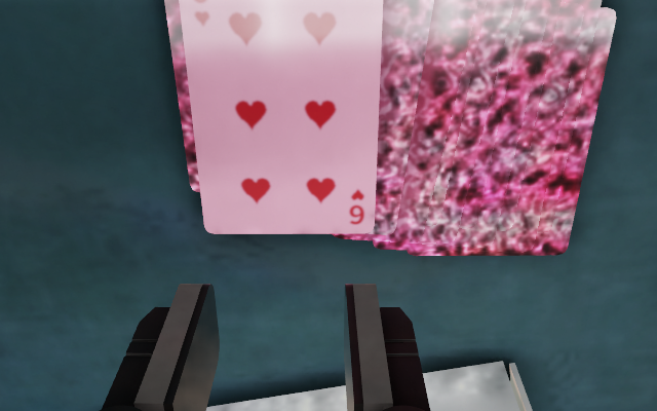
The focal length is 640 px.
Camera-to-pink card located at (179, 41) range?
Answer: approx. 186 mm
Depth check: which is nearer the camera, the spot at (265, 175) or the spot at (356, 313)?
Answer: the spot at (356, 313)
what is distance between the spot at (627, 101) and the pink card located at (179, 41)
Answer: approx. 140 mm
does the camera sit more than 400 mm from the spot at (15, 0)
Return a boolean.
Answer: false
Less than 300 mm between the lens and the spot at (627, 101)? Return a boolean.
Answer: true
